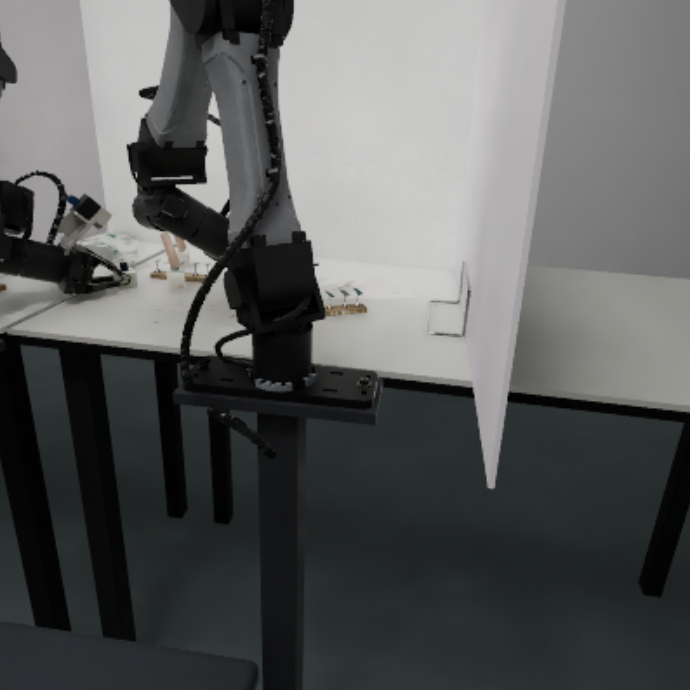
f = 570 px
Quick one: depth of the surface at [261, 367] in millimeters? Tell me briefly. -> Estimated at 582 millimeters.
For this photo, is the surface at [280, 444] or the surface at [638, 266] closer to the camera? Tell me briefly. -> Should be the surface at [280, 444].
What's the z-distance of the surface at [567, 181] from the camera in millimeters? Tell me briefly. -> I'd estimate 2077 millimeters.
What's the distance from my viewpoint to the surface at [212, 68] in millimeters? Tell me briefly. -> 529 millimeters.
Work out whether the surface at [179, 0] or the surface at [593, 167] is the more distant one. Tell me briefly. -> Looks like the surface at [593, 167].
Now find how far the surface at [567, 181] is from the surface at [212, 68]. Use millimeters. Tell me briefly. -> The distance is about 1849 millimeters.
